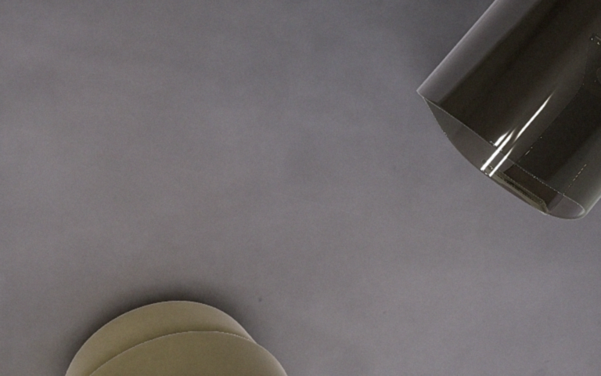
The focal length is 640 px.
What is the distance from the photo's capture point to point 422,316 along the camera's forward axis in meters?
0.293

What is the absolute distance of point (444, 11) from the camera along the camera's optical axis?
228 millimetres

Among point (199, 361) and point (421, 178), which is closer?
point (199, 361)

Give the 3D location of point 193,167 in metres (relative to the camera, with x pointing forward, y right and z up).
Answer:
(0.217, -0.036, 0.007)

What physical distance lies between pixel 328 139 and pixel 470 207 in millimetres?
80

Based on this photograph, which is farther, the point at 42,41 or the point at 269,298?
the point at 269,298

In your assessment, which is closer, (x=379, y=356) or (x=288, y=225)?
(x=288, y=225)

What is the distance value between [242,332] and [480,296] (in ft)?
0.421

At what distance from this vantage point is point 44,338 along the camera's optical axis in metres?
0.224

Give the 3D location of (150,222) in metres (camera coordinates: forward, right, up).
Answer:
(0.220, -0.051, -0.012)

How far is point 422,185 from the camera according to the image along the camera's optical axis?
25.9cm

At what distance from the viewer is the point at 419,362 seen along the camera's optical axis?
30.6cm

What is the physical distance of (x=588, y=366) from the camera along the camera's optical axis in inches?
14.35

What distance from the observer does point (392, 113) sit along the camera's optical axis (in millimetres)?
238

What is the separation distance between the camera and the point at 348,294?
26.9 centimetres

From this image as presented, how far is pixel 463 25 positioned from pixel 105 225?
0.144 meters

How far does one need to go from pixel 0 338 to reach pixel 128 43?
0.359 feet

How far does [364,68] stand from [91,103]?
0.303 ft

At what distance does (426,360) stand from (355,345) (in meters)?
0.045

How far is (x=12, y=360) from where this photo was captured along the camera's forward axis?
0.730 ft

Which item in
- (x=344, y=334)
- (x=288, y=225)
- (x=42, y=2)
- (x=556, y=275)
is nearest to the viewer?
(x=42, y=2)

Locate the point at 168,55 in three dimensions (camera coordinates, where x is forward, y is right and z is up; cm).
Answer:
(19.7, -4.0, 4.1)

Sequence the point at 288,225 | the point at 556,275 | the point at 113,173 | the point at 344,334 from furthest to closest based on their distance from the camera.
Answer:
the point at 556,275 > the point at 344,334 > the point at 288,225 > the point at 113,173
